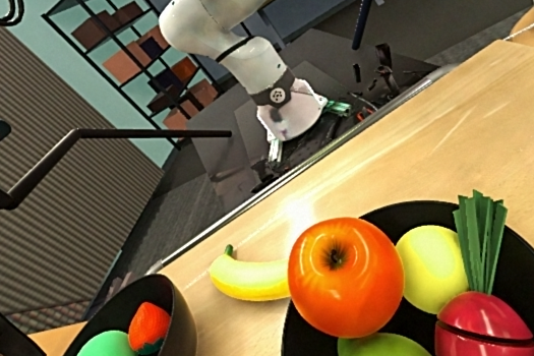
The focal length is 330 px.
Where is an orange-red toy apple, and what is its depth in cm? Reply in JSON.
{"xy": [338, 301], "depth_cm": 18.5}
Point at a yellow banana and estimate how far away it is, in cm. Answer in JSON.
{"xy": [270, 286], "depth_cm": 31.7}
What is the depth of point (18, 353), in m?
0.199
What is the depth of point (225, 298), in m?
0.382
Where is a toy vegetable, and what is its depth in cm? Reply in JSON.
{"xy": [484, 224], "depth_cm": 19.8}
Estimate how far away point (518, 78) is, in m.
0.380
